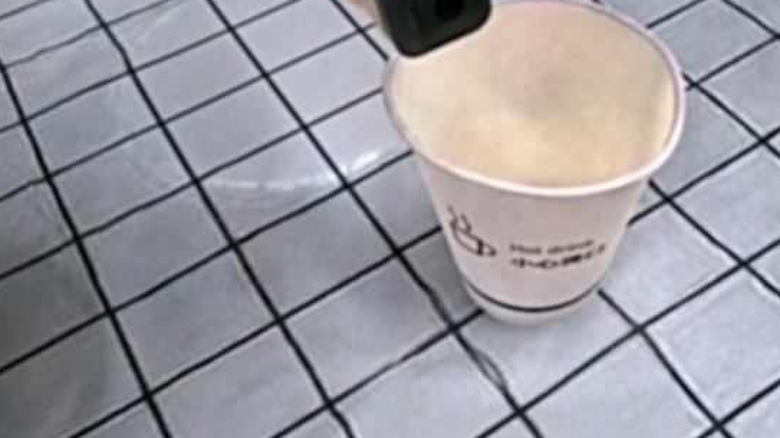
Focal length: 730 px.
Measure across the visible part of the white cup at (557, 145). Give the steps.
True size ≈ 7.2 cm
Edge pixels: (432, 202), (683, 89)
Size in the image = √((683 − 432)² + (202 − 89)²) = 275 px
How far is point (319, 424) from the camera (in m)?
0.232
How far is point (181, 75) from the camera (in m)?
0.321
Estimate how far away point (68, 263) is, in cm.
27.0
